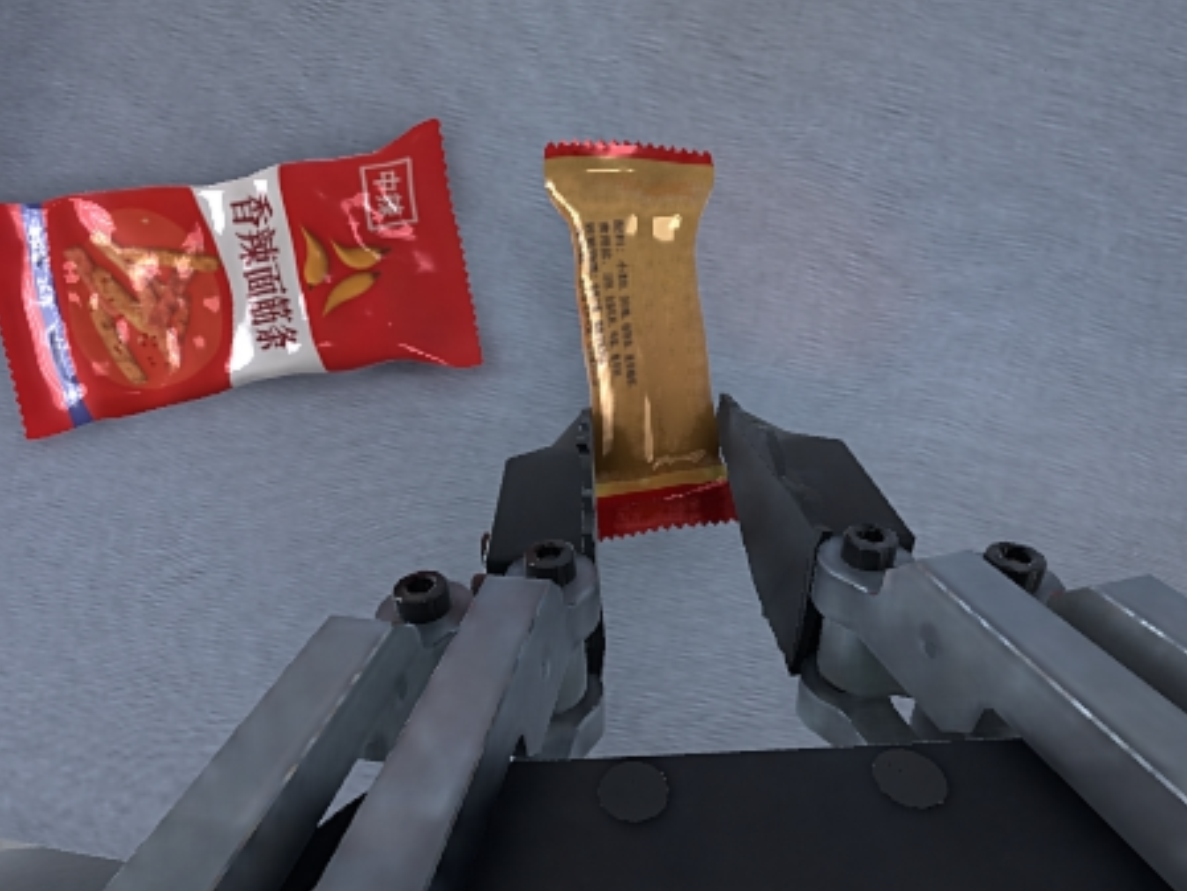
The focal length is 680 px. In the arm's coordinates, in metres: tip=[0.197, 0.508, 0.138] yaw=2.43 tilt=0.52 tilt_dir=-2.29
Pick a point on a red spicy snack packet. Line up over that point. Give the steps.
Red spicy snack packet: at (228, 281)
Going straight down, the gripper lands at: (638, 438)
Error right in the image ≈ -0.106 m
Error up in the image ≈ 0.047 m
Image right, in the arm's axes = (cos(yaw), sin(yaw)) = (cos(2.43), sin(2.43)) = (-0.757, 0.653)
Image up, in the arm's axes = (-sin(yaw), cos(yaw)) = (-0.653, -0.757)
Move = error right × image right + error up × image up = -0.106 × (-0.757, 0.653) + 0.047 × (-0.653, -0.757) = (0.050, -0.105) m
Goal = tip + move = (0.197, 0.508) + (0.050, -0.105) = (0.247, 0.403) m
Distance to move = √(0.050² + (-0.105)²) = 0.116 m
Lined up to begin with (within 0.02 m)? 0.116 ≥ 0.02, so no
